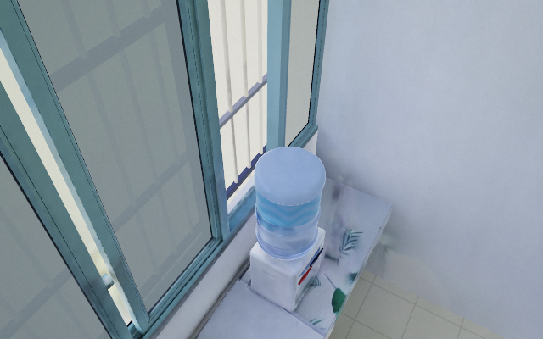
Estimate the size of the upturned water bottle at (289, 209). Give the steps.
Real size ≈ 46.5 cm
Endpoints: (289, 146), (289, 260)
Size in pixels = 260 − 146 = 114 px
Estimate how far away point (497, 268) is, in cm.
246.0
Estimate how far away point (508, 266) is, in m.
2.410
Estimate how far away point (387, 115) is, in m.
2.190
